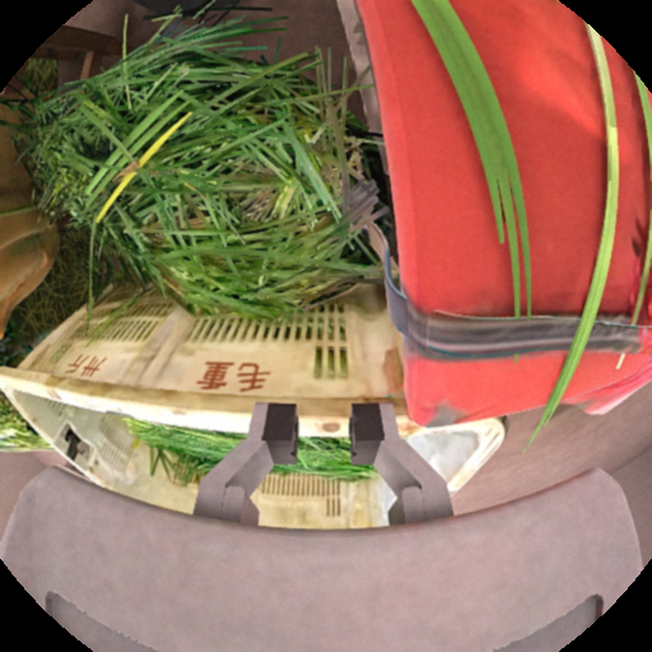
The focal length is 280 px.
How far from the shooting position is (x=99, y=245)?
229 millimetres

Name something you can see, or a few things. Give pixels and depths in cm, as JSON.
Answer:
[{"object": "long green leaf", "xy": [475, 84], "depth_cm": 4.7}]

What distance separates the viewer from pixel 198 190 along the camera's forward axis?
195mm

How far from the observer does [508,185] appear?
0.210 feet

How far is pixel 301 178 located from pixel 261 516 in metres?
0.59

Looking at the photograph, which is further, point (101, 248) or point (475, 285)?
point (101, 248)

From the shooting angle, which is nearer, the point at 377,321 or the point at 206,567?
the point at 206,567

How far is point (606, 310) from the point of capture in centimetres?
8.9

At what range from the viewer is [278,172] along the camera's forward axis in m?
0.20

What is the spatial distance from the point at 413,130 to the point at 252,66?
0.585 feet

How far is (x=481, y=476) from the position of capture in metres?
1.05

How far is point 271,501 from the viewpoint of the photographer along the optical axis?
492 millimetres

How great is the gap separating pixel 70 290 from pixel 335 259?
1.832 feet

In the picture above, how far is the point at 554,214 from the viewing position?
0.07 meters

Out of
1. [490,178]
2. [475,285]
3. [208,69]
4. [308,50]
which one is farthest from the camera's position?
[308,50]

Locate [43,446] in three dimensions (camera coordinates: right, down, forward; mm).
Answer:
(-543, 232, 292)

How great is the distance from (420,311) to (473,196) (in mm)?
46

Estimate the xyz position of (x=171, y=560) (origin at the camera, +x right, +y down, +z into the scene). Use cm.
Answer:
(-3.5, 5.3, 3.9)
